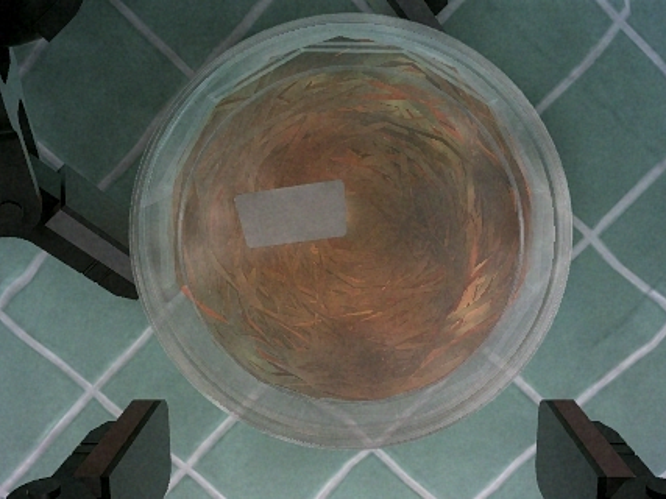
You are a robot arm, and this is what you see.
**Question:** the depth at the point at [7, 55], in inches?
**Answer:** 5.8 in

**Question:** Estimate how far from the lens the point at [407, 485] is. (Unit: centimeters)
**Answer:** 21.4 cm

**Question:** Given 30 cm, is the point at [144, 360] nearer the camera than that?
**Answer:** yep

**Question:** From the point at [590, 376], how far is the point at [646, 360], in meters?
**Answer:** 0.018 m

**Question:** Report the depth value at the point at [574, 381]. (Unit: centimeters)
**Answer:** 20.7 cm

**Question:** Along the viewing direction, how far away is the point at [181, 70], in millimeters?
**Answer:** 193 mm

